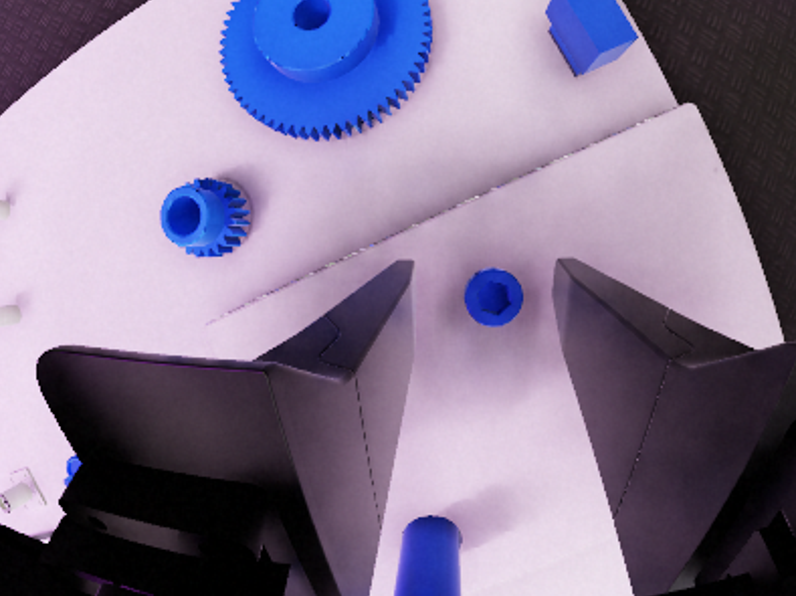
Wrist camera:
### So if I just push forward from here, do I pass within 4cm of the blue block at pixel (580, 11)?
[a] Yes
[b] No
b

### How far must the jaws travel forward to reach the level of the blue block at pixel (580, 11)?
[a] 0.8cm
[b] 4.8cm
[c] 1.5cm
[d] 2.6cm
d

### At what distance from the camera does point (340, 293) appear?
[a] 12.4cm
[b] 3.1cm
[c] 6.2cm
a

